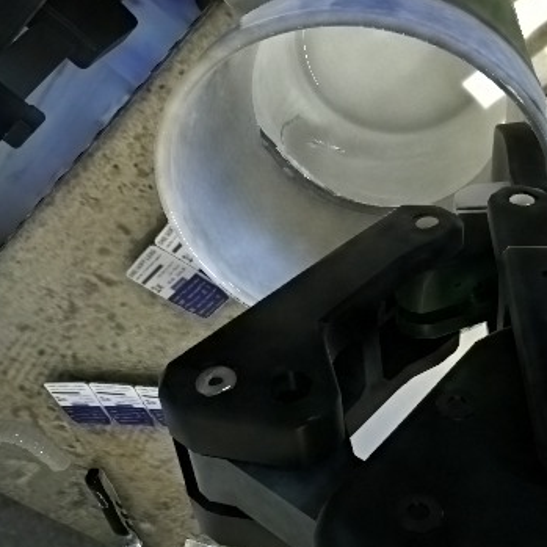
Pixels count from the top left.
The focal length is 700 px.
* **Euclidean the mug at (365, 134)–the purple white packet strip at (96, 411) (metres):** 0.323
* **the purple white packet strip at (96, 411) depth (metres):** 0.461
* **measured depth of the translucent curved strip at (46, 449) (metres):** 0.514
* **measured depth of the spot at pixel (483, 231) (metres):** 0.124
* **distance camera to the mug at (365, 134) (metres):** 0.194
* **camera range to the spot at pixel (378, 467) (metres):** 0.080
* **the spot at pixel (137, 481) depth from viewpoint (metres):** 0.533
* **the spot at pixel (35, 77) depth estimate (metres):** 0.314
